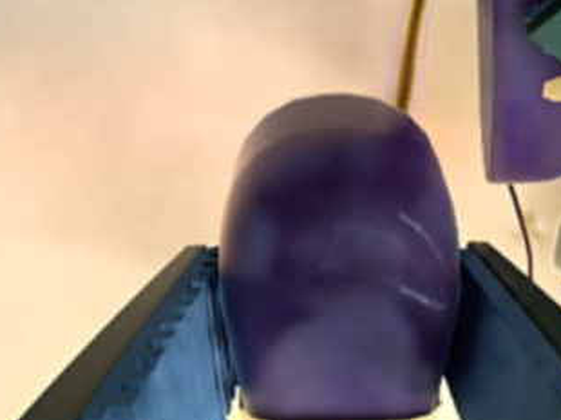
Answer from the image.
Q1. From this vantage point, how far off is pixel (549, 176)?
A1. 13.3 centimeters

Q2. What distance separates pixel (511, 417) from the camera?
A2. 4.5 centimeters

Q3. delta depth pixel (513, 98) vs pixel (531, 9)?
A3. 2.2 centimeters

